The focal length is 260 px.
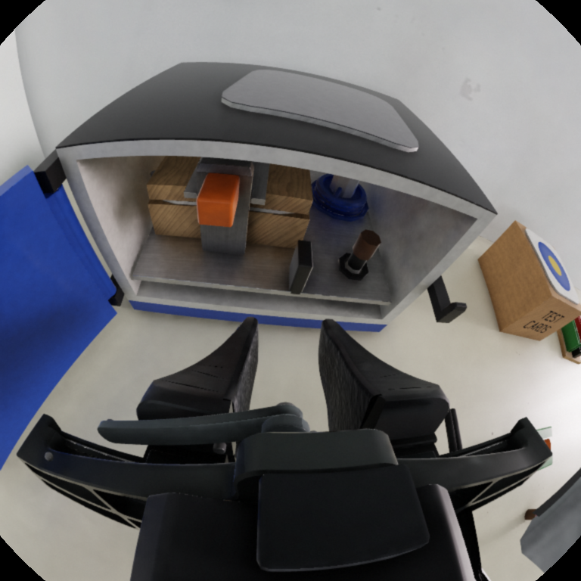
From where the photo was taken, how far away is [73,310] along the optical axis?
0.446 ft

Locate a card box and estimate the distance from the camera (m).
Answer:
[535, 318], 0.258 m

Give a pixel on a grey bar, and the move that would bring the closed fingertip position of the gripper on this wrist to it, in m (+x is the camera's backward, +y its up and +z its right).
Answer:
[220,196], offset (-0.002, 0.070, -0.036)

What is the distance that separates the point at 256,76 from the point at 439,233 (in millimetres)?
177

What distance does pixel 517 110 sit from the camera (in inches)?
8.17

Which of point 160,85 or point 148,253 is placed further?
point 148,253

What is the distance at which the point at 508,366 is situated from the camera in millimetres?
270

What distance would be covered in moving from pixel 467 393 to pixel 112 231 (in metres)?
0.369

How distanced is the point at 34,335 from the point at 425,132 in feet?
1.034

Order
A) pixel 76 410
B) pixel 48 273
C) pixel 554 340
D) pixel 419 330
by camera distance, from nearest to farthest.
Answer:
pixel 48 273 < pixel 76 410 < pixel 419 330 < pixel 554 340

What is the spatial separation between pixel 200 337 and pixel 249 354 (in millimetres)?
152

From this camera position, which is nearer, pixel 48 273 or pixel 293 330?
pixel 48 273

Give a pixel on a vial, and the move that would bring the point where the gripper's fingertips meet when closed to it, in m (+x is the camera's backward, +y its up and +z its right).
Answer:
[358,259], offset (-0.075, 0.045, 0.054)

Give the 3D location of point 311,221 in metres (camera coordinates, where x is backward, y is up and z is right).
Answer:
(-0.239, 0.065, 0.019)

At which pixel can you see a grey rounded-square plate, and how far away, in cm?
[321,110], 12.2 cm

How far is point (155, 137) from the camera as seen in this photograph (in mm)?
86

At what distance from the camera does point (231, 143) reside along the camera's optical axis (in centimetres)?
9.2

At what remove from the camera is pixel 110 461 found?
0.038 meters

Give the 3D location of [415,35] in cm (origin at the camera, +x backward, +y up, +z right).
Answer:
(-17.6, 29.7, 14.6)

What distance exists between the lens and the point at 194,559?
0.019m

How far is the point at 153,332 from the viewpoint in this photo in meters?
0.214
